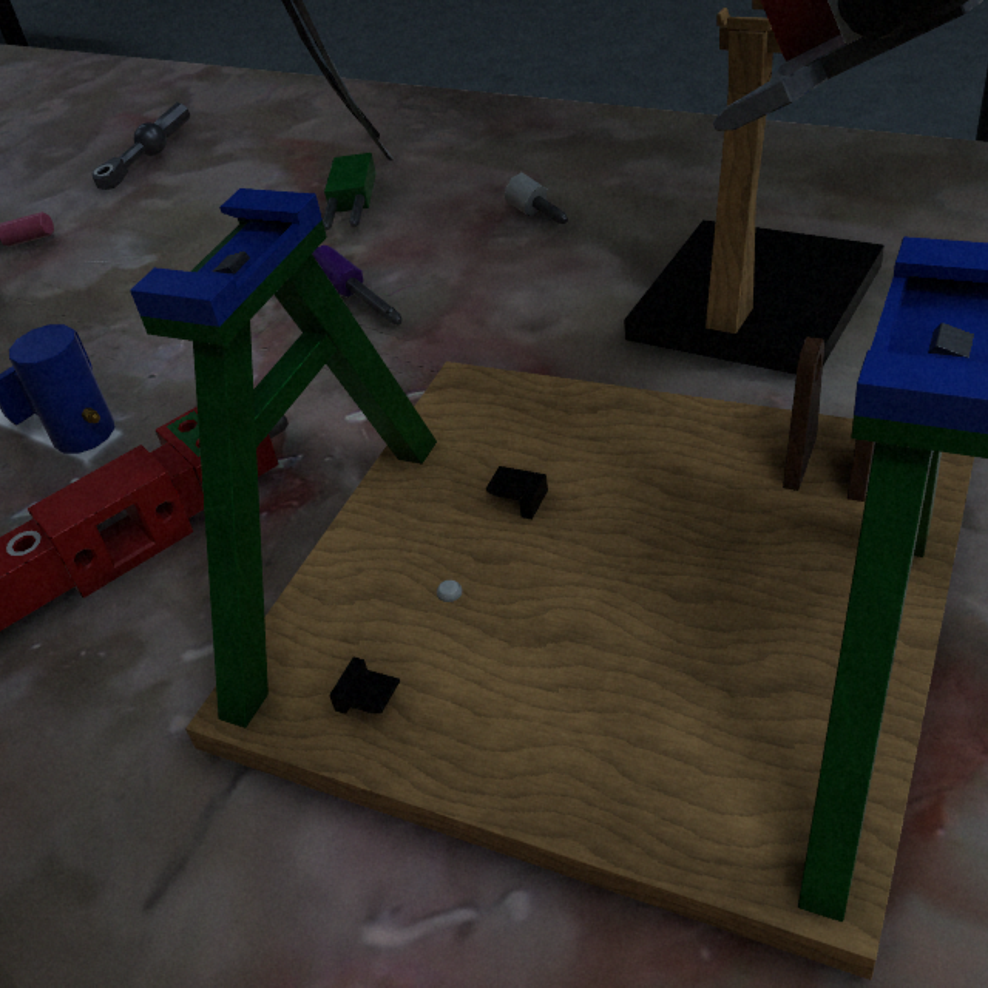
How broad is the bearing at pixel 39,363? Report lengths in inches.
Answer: Measured across, the bearing at pixel 39,363 comes to 1.6 inches.
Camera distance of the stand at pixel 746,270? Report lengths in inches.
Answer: The camera sees the stand at pixel 746,270 at a depth of 16.3 inches.
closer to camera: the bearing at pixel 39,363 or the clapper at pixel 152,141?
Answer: Of the bearing at pixel 39,363 and the clapper at pixel 152,141, the camera is closer to the bearing.
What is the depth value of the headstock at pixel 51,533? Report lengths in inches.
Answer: The camera is separated from the headstock at pixel 51,533 by 14.8 inches.
